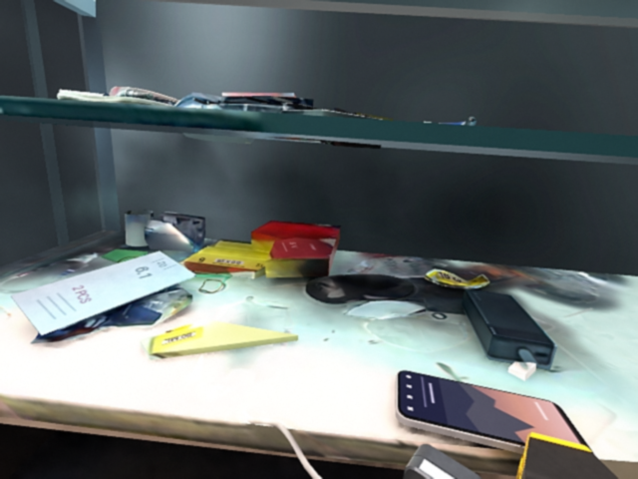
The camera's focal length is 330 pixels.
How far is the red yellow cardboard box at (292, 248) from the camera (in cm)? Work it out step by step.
Actual size ≈ 15.0 cm
Edge pixels: (255, 248), (336, 248)
Apparent size = 336 − 255 = 81 px
Depth = focal length × actual size ÷ apparent size = 330 × 15.0 ÷ 81 = 61.1 cm
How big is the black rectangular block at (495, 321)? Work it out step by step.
Actual size ≈ 14.5 cm
Edge pixels: (465, 288), (537, 368)
Apparent size = √((537 − 465)² + (368 − 288)²) = 108 px
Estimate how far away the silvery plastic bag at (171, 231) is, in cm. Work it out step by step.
Actual size ≈ 11.3 cm
Edge pixels: (144, 229), (205, 234)
Apparent size = √((205 − 144)² + (234 − 229)²) = 61 px
Depth = focal length × actual size ÷ apparent size = 330 × 11.3 ÷ 61 = 61.1 cm
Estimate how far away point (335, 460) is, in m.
0.321
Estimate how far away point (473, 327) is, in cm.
43.2
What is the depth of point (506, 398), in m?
0.302
